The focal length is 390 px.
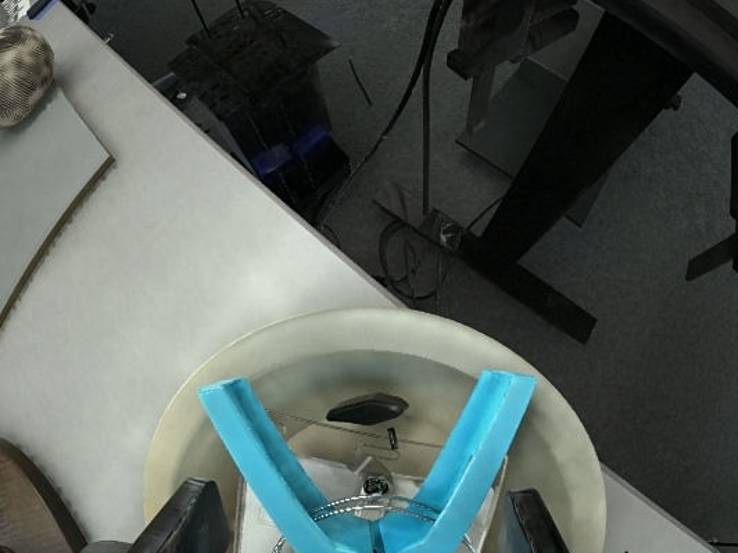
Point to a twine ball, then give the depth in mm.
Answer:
(3, 86), 159 mm

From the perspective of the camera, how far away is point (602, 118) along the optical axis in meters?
0.304

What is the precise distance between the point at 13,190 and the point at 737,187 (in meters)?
0.510

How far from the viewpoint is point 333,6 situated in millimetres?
1197

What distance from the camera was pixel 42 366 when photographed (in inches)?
6.13

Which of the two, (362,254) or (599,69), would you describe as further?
(362,254)

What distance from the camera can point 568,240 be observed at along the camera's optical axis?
35.96 inches

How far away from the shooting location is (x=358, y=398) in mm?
122

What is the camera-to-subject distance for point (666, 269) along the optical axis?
0.870m

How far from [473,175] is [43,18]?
0.975 m

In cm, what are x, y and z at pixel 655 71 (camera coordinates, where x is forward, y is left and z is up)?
(22.0, -23.1, 16.7)

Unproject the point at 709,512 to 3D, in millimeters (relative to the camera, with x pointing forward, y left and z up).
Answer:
(669, -991, -727)

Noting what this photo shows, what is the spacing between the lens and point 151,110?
0.191 m

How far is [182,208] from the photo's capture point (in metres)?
0.171

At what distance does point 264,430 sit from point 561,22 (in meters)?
0.307

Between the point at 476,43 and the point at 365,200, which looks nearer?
the point at 476,43

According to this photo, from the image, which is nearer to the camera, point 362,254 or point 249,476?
point 249,476

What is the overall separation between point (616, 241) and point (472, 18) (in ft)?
3.124
